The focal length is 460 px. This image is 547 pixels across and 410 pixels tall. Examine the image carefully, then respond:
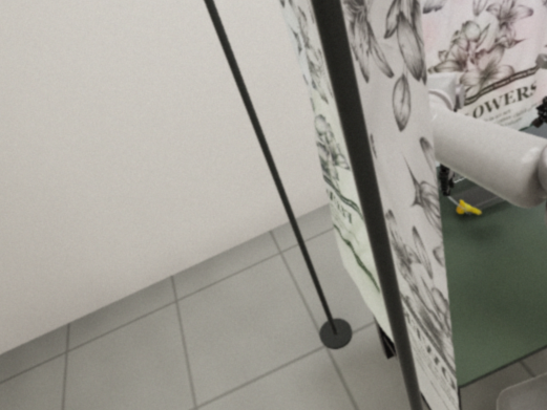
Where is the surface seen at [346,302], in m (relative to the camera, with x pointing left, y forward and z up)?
(-0.329, 2.060, -0.436)

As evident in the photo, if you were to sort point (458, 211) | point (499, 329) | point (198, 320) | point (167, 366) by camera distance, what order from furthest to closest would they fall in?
point (198, 320) → point (167, 366) → point (458, 211) → point (499, 329)

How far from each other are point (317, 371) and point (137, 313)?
1040 mm

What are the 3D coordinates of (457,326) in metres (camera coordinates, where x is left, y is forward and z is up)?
(-0.415, 1.041, -0.274)

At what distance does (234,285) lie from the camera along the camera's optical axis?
233.0cm

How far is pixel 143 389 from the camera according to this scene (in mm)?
2046

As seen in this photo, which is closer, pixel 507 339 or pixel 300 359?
pixel 507 339

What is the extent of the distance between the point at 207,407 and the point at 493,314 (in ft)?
4.231

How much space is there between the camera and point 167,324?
227.6 centimetres

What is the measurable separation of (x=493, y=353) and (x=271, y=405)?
3.540ft

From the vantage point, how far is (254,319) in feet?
7.031

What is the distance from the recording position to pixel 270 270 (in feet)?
7.664

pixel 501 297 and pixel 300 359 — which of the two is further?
pixel 300 359

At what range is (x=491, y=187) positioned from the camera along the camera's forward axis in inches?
26.20

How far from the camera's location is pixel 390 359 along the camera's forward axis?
1.814m

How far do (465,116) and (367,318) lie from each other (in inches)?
55.08

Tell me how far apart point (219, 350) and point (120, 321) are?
0.638 m

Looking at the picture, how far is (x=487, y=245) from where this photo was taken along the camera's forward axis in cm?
117.2

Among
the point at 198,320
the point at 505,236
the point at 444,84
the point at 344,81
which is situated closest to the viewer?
the point at 344,81

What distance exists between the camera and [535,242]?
3.730 ft

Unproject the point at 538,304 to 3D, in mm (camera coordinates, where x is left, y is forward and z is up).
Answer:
(-587, 1023, -221)

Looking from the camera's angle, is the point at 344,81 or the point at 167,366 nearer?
the point at 344,81

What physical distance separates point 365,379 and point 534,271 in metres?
0.909
